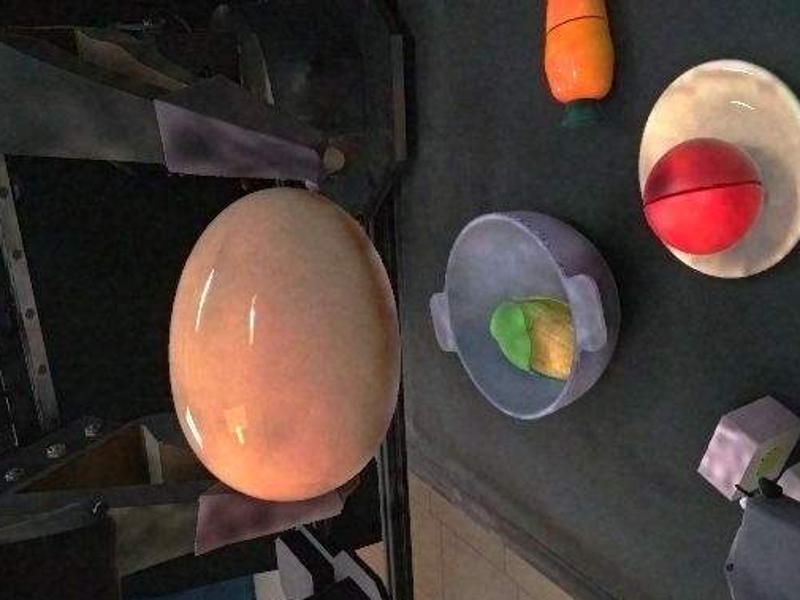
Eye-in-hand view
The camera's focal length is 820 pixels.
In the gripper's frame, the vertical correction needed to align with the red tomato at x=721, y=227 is 1.4 inches down.
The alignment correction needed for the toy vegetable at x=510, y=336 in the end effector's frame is 1.1 inches right and 4.9 inches down.
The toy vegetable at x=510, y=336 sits 15.8 inches from the gripper's fingertips.
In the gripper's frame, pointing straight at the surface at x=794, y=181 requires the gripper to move down.
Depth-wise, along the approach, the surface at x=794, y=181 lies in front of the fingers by 11.4 inches.
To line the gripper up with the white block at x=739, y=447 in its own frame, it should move 4.9 inches right and 5.3 inches down.
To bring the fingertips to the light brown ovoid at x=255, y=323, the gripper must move 1.2 inches left, 0.1 inches up and 2.5 inches forward.
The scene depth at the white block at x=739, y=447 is 14.6 inches.
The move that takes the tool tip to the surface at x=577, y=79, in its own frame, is 2.3 inches right, 0.7 inches up and 14.4 inches forward.
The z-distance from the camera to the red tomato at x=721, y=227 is 13.8 inches.
